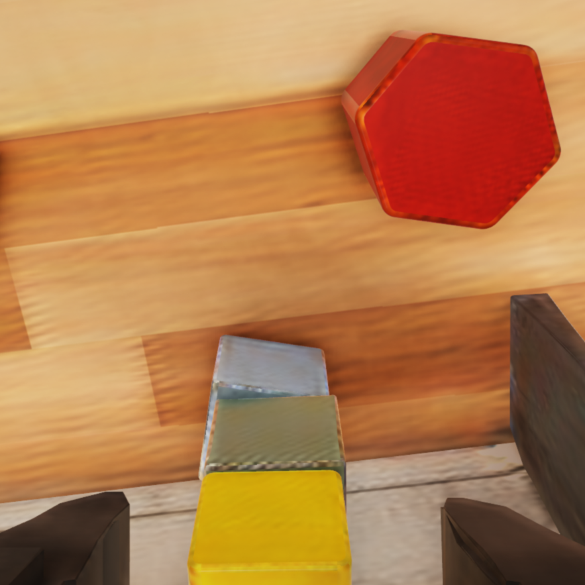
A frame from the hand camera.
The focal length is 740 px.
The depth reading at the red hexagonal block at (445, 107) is 147 mm.
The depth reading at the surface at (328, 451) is 157 mm.
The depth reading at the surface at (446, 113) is 147 mm.
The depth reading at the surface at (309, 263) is 201 mm.
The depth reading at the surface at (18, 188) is 193 mm.
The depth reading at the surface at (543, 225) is 198 mm.
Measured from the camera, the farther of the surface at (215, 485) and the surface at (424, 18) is the surface at (424, 18).
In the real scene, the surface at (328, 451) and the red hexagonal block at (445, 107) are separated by 75 mm, point to point.
